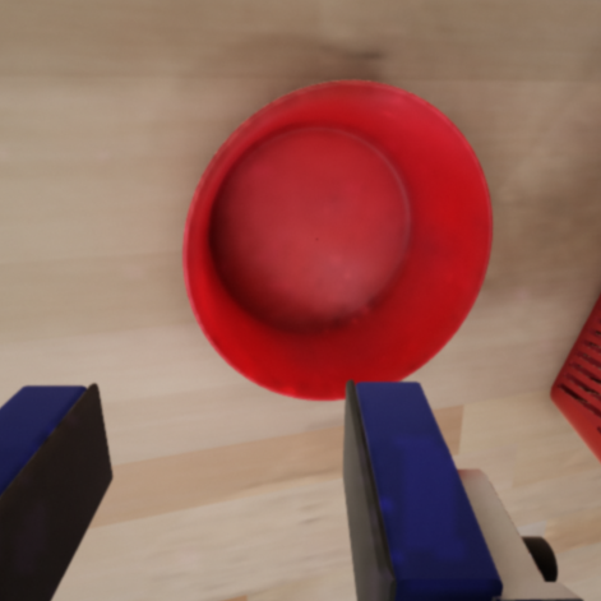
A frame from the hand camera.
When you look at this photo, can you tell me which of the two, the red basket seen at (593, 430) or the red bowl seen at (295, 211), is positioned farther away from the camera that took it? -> the red basket
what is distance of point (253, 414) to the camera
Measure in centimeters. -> 24.1 centimeters
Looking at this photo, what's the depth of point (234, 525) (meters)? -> 0.260 meters
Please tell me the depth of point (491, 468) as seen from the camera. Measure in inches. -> 11.7 inches
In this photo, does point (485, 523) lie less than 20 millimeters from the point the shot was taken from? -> no
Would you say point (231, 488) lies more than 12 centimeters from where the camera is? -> yes
